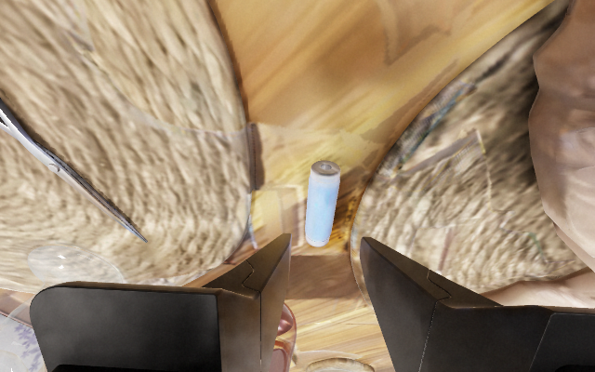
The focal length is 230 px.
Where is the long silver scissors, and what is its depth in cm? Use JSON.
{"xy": [62, 168], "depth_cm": 12.9}
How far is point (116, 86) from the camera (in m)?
0.106
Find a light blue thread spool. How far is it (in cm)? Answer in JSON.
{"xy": [322, 187], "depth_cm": 11.9}
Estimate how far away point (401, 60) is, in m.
0.100
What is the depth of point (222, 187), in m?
0.137
